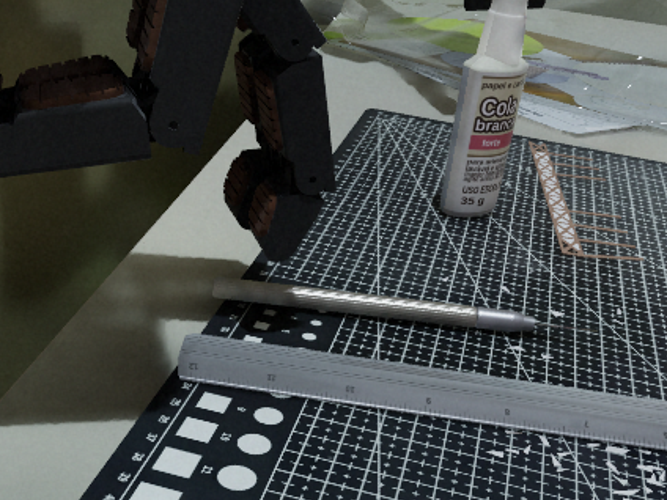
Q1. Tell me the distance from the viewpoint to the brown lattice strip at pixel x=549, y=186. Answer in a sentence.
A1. I'd estimate 531mm.

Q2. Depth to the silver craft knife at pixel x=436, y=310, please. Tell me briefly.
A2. Looks like 369mm.

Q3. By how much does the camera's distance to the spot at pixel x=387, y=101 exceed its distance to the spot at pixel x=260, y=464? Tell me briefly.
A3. by 379mm

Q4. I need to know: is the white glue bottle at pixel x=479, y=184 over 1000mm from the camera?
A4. No.

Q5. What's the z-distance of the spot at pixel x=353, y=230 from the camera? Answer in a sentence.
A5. The camera is 447mm from the spot at pixel x=353, y=230.

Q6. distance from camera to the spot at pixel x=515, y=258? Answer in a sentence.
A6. The camera is 442mm from the spot at pixel x=515, y=258.

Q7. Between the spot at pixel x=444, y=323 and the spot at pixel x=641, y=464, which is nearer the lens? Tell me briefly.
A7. The spot at pixel x=641, y=464, it seems.

